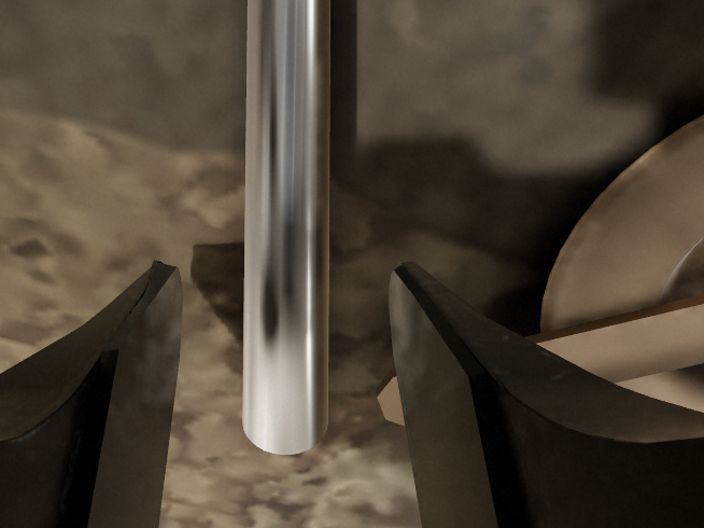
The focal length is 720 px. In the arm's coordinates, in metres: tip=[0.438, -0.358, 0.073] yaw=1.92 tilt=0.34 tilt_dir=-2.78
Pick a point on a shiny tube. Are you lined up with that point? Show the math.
Shiny tube: pixel (297, 15)
Where the gripper would land: (281, 223)
Gap right in the image ≈ 0.003 m
Gap up in the image ≈ 0.050 m
Image right, in the arm's axes = (cos(yaw), sin(yaw)) = (cos(1.92), sin(1.92)) = (-0.342, 0.940)
Image up, in the arm's axes = (-sin(yaw), cos(yaw)) = (-0.940, -0.342)
Move = gap right × image right + gap up × image up = 0.003 × (-0.342, 0.940) + 0.050 × (-0.940, -0.342) = (-0.048, -0.014) m
Target = tip + move = (0.438, -0.358) + (-0.048, -0.014) = (0.390, -0.372) m
Distance to move = √((-0.048)² + (-0.014)²) = 0.050 m
Lined up (within 0.02 m)? 0.050 ≥ 0.02, so no
